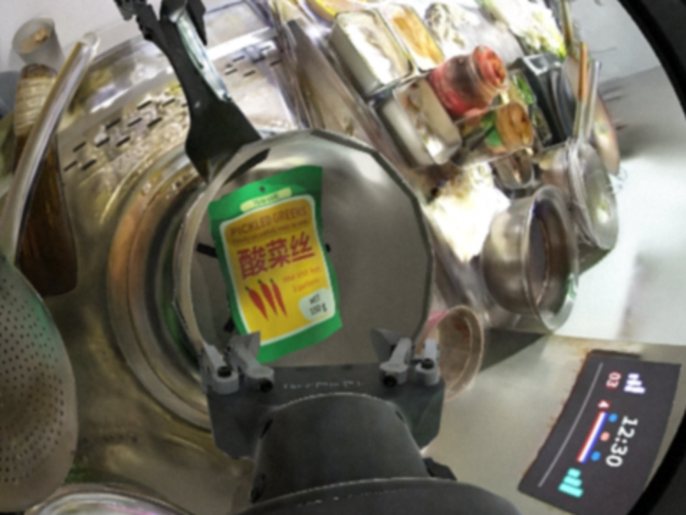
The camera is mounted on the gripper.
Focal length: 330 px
lens-to-steel strainer at (45, 485) distance (centimetres) = 18.0
lens-to-surface at (53, 88) distance (centimetres) = 17.6
the surface at (43, 121) depth (from camera) (centimetres) = 18.0
3D dist the steel strainer at (45, 485) to the surface at (528, 223) (centimetres) = 73.7
farther from lens, the surface at (42, 407) or the surface at (528, 223) = surface at (528, 223)
the surface at (370, 232) depth from viewpoint (centimetres) = 39.9
the surface at (161, 325) z-depth (centimetres) = 31.9
